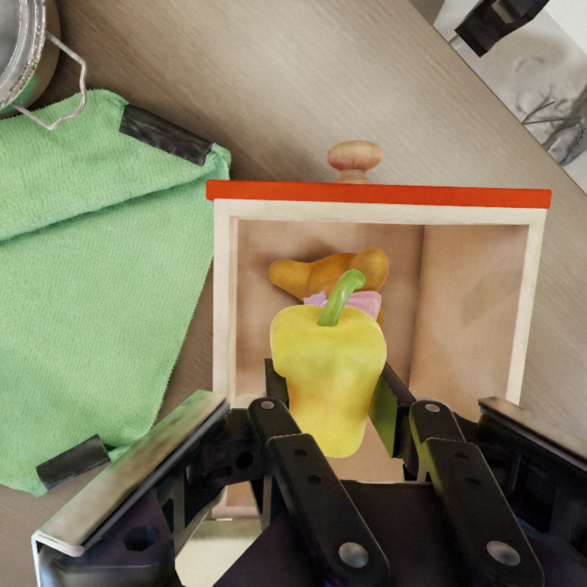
is the silver pot at [32, 81] left of the jaws
Answer yes or no. yes
I need the approach-axis distance from the fingertips to the silver pot at [32, 81]. Use inches. Leave out the unit. 2.1
